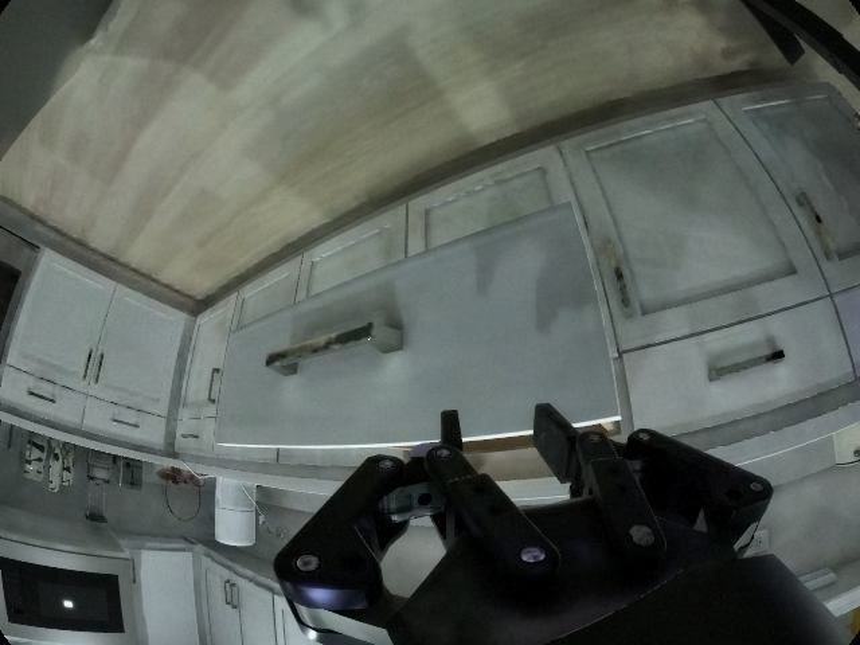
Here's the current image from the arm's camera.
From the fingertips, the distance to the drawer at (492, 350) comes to 8.5 centimetres.
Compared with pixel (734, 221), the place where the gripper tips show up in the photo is lower.
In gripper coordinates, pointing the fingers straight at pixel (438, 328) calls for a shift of 2.0 centimetres left and 2.4 centimetres up.
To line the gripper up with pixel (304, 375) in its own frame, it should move 14.6 centimetres left and 3.3 centimetres down.
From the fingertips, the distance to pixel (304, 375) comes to 23.3 centimetres.
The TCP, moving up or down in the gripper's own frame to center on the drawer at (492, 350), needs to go 1.5 centimetres up.
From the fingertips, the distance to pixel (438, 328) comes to 12.0 centimetres.
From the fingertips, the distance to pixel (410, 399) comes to 11.1 centimetres.
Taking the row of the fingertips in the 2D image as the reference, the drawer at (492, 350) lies above it.
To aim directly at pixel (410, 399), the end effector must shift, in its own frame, down.
